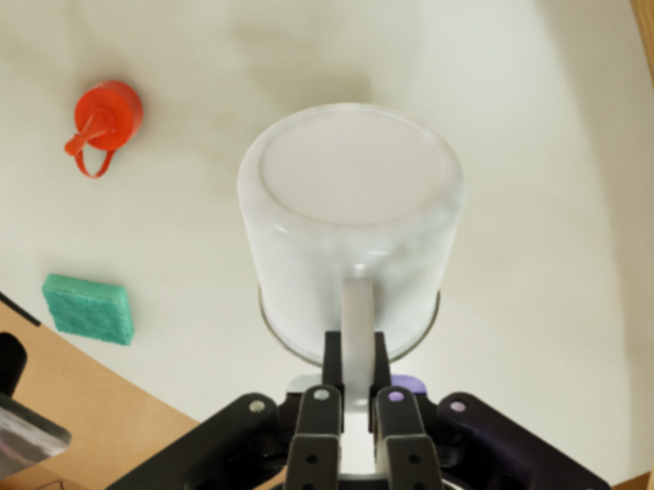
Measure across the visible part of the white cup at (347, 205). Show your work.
Real size ≈ 12.2 cm
Edge pixels: (308, 364), (372, 104)
Size in pixels = sqrt((372 - 308)^2 + (364 - 104)^2) = 268 px
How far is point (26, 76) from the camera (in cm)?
18.5
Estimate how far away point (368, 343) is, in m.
0.13
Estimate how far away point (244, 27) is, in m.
0.18
